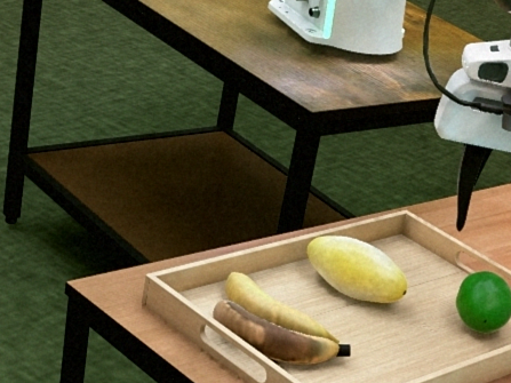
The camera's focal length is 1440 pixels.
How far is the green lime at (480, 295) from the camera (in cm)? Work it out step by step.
Physical size ~ 7.1 cm
Opposite edges: (467, 276), (501, 327)
Size in pixels = sqrt((501 - 467)**2 + (327 - 276)**2) = 61 px
Distance from the camera = focal length * physical size / size in pixels = 1440 * 7.1 / 61 = 167.6 cm
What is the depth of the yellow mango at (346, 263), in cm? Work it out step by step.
Physical size ~ 12.8 cm
Opposite edges: (308, 245), (405, 293)
Size in pixels = sqrt((405 - 308)**2 + (293 - 245)**2) = 108 px
Distance from the camera = focal length * physical size / size in pixels = 1440 * 12.8 / 108 = 170.7 cm
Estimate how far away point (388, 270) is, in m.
1.630
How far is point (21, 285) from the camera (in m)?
2.505
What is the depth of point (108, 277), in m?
1.618
